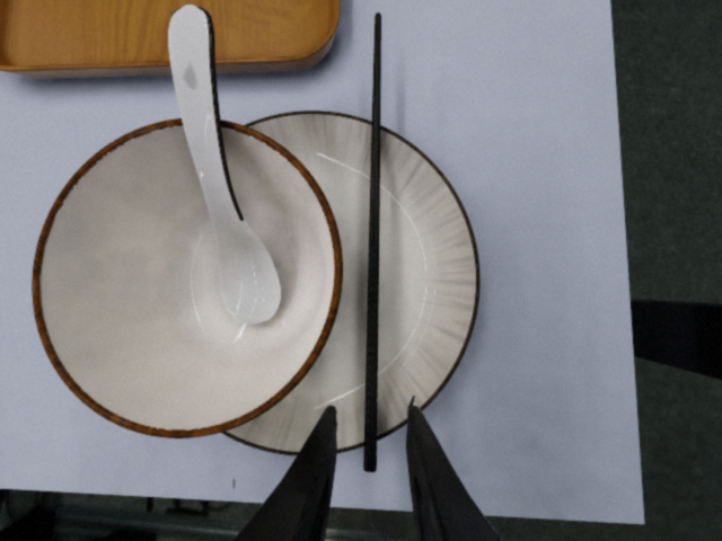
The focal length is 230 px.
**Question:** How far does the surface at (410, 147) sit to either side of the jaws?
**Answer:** right 0.017 m

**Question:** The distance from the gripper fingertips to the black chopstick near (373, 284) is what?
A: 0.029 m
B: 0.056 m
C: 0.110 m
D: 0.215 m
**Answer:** B: 0.056 m

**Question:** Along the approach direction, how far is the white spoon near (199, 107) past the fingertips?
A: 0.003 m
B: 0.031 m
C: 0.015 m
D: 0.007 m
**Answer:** B: 0.031 m

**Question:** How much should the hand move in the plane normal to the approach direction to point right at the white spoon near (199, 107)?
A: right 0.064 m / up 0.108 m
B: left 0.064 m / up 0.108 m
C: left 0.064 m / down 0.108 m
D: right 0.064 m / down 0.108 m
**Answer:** B: left 0.064 m / up 0.108 m

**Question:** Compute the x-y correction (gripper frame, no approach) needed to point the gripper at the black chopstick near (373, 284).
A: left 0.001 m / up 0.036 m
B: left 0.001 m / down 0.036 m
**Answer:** A: left 0.001 m / up 0.036 m

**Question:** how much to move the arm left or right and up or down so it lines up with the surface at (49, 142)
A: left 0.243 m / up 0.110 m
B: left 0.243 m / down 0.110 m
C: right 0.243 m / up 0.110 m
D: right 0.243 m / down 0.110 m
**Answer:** A: left 0.243 m / up 0.110 m

